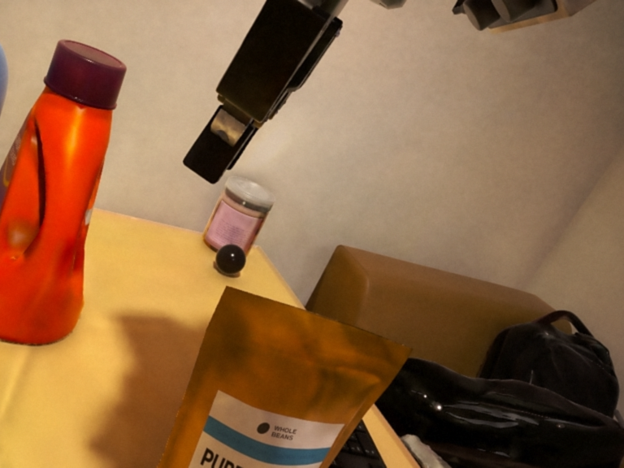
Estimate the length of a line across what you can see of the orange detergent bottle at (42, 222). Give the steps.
Actual size ≈ 24.5 cm
Endpoints: (0, 339), (86, 105)
Apparent size = √((86 - 0)² + (339 - 105)²) = 249 px
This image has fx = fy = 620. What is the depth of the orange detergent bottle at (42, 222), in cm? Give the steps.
Depth = focal length × actual size / apparent size = 620 × 24.5 / 249 = 61.0 cm
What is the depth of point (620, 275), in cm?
133.2
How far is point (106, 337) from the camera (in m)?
0.705
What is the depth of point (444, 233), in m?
1.328
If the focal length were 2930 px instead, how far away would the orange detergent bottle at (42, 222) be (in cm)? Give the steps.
Depth = focal length × actual size / apparent size = 2930 × 24.5 / 249 = 288.3 cm
